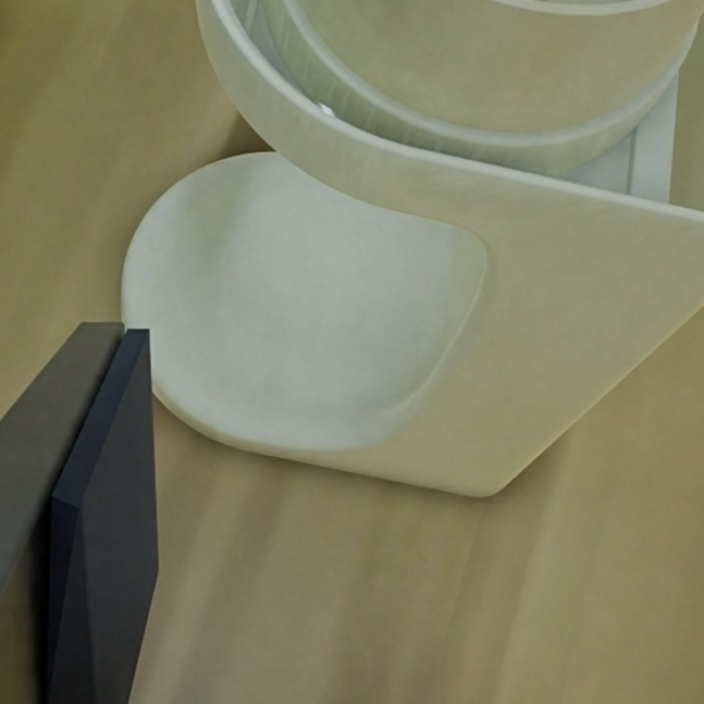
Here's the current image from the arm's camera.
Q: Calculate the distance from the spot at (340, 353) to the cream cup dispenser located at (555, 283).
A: Approximately 5.7 inches.
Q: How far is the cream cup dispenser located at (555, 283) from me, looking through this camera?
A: Approximately 11.1 inches.
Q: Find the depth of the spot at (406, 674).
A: Approximately 15.6 inches.
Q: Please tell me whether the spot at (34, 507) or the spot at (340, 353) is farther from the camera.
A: The spot at (340, 353).
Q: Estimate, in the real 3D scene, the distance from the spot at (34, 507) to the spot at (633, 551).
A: Approximately 14.3 inches.
